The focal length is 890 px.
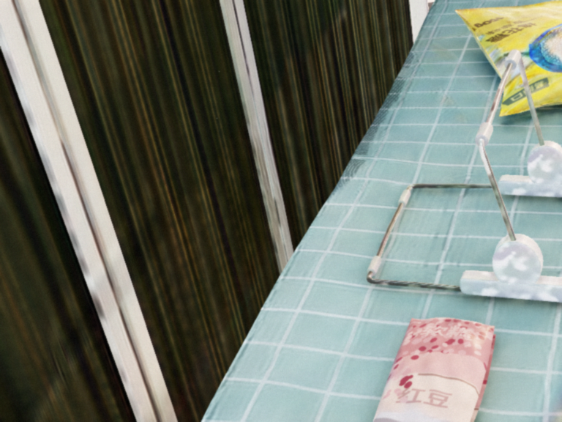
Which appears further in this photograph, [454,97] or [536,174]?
[454,97]

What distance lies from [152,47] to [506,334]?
1.776ft

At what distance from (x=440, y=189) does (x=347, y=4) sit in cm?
80.4

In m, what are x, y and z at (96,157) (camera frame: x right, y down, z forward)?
(-0.181, -0.053, 0.875)

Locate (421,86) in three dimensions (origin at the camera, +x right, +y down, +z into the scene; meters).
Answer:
(0.157, -0.139, 0.992)

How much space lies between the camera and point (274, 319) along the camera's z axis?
0.68 m

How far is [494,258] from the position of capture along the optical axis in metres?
0.64

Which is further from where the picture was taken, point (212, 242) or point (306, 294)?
point (212, 242)

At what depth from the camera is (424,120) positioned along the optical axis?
91.8cm

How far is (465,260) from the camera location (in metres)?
0.71

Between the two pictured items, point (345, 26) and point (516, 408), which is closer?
point (516, 408)

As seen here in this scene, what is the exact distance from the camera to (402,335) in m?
0.65

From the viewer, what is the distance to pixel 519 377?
1.927 feet

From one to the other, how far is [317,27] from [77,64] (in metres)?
0.66

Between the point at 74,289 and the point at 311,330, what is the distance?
0.912ft

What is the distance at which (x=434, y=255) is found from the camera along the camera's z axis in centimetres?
72.2

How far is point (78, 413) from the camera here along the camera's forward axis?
2.733 feet
